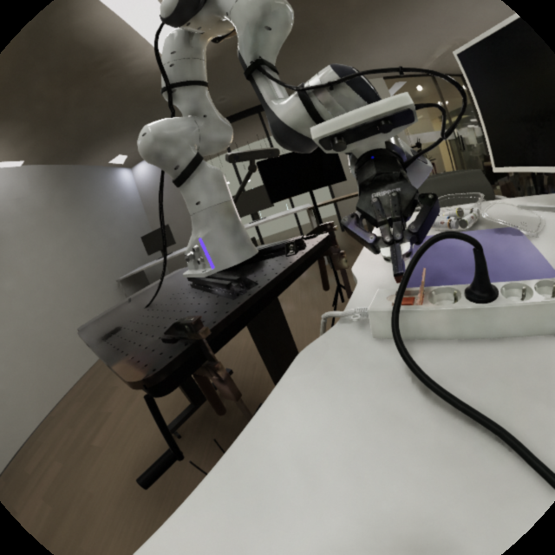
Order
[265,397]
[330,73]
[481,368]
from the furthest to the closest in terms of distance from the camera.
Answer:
[265,397] > [330,73] > [481,368]

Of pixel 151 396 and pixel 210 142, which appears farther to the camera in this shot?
pixel 210 142

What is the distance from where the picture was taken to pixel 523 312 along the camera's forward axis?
145 mm

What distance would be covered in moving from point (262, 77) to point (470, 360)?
48.6 cm

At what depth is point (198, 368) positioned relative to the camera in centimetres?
31.9

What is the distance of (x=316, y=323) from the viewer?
5.774 ft

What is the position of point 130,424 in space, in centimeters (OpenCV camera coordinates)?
(-96.9, 96.9, 121.4)

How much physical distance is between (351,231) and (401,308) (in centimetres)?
10.8

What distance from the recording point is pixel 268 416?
20.8cm

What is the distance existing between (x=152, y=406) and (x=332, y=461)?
253 mm

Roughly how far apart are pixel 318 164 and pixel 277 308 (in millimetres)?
1143

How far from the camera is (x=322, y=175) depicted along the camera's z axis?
4.604ft

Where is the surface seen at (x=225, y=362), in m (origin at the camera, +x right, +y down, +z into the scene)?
(-0.368, 0.603, 1.657)

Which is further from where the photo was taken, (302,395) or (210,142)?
(210,142)

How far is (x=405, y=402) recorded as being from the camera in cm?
16.7

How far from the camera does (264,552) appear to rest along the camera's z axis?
84mm

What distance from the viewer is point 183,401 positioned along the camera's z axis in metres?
1.34

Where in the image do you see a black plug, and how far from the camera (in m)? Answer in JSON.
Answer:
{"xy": [488, 294], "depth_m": 0.172}
